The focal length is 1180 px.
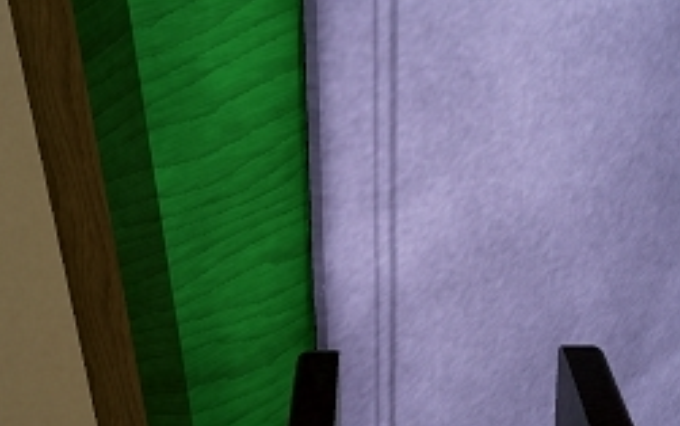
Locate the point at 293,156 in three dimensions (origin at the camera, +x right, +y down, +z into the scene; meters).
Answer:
(-0.009, -0.011, 0.218)

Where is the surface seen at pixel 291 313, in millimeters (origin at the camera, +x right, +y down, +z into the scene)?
(-10, 20, 237)

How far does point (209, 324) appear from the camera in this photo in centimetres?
22.3

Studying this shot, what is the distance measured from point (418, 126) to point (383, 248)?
0.087ft

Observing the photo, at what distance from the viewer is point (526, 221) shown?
27.1 centimetres

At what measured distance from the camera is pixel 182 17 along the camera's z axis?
18.8cm

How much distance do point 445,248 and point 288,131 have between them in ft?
0.182

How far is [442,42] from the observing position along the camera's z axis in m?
0.225

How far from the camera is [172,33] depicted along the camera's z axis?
0.618ft

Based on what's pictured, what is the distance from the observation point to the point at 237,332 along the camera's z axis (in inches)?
9.00

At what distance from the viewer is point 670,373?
0.357 meters

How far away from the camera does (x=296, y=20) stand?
8.05 inches

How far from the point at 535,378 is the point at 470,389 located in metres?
0.027

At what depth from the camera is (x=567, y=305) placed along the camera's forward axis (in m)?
0.299

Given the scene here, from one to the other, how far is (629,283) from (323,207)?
126 millimetres

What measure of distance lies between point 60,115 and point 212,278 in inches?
3.13

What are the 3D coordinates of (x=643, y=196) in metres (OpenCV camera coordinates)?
(0.078, -0.004, 0.302)
